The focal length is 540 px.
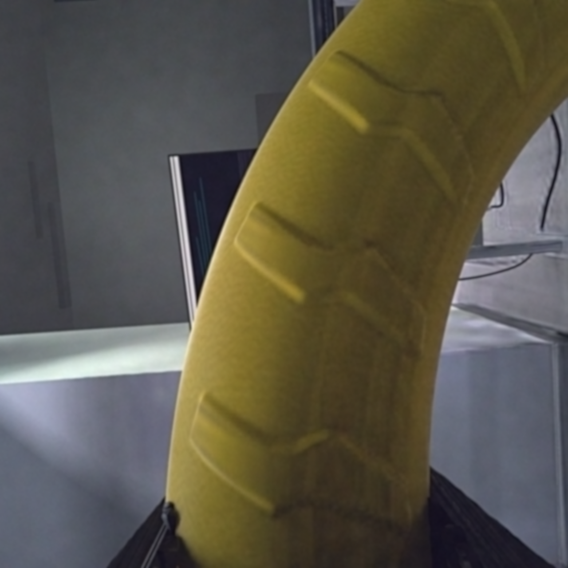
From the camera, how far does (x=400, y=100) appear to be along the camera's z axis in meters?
0.077

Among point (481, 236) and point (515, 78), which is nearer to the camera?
point (515, 78)

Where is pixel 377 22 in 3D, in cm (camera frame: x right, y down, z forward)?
(1.5, -4.1, 8.4)

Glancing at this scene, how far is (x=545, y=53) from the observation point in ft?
0.280

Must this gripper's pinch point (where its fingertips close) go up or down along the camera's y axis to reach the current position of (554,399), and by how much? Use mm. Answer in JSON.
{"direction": "down", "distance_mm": 310}

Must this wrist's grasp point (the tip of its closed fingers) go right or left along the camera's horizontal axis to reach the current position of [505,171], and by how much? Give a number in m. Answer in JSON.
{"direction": "right", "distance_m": 0.034}

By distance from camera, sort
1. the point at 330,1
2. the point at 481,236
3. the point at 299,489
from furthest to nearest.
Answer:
the point at 481,236 > the point at 330,1 > the point at 299,489

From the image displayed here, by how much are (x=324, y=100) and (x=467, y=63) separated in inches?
0.85

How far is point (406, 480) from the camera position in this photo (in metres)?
0.072

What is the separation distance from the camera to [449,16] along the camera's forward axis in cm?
8.1

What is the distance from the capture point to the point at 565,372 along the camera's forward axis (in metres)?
1.619

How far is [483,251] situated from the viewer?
5.221 feet

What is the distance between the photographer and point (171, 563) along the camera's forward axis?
0.068 meters

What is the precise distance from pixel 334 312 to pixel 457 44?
45 millimetres

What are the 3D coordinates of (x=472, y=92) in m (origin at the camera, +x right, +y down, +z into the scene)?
(0.028, -0.028, 0.080)

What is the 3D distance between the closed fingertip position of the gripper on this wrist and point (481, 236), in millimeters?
1651

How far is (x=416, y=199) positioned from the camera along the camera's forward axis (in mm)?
76

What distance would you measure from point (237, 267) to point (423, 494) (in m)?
0.041

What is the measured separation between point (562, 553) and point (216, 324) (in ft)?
6.509

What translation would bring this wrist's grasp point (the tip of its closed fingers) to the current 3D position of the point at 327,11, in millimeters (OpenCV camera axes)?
(71, -506, 837)

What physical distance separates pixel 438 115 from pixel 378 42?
0.016m

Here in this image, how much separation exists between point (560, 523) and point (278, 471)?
193.4 centimetres

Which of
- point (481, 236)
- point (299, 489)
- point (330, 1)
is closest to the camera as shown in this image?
point (299, 489)

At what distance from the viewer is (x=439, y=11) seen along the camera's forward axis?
0.082 meters

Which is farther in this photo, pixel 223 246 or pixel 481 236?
pixel 481 236

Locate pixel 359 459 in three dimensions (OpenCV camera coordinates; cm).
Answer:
(0.9, 2.2, 6.7)
